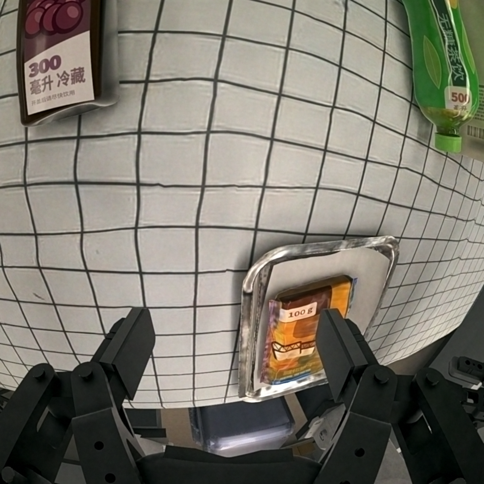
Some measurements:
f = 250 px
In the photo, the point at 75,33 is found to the left of the gripper.
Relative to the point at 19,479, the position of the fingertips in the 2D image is higher.
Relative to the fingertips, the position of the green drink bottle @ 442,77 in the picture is higher.
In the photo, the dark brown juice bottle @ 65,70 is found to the left of the gripper.
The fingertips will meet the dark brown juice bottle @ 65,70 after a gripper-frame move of 8.3 centimeters to the left, 12.5 centimeters up and 1.3 centimeters forward.
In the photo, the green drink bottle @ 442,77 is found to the right of the gripper.
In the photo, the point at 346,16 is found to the right of the gripper.
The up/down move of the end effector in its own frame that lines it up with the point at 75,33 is 14.5 centimeters up.
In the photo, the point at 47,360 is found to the left of the gripper.
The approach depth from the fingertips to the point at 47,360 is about 5.9 centimeters.
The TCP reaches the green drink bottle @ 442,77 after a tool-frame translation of 18.0 centimeters to the right, 16.3 centimeters up and 8.3 centimeters forward.
